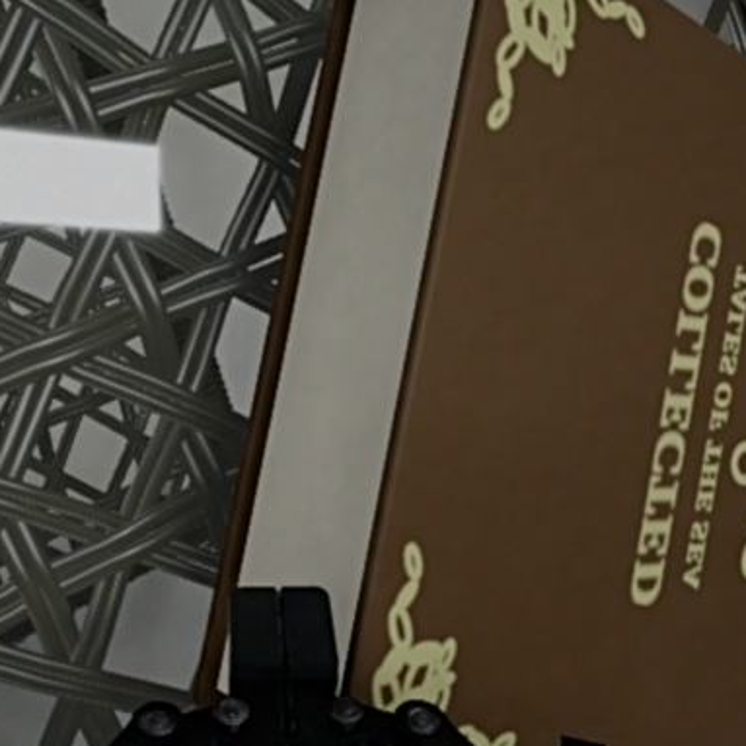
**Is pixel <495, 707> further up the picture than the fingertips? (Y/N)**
N

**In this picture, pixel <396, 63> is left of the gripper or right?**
right

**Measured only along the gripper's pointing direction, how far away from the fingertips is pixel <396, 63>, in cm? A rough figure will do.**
7

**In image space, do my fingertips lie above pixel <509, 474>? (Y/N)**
N

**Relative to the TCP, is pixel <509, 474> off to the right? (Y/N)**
Y

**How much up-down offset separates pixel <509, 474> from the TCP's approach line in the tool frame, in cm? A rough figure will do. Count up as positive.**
2

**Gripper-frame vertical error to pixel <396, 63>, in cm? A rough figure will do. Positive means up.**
8

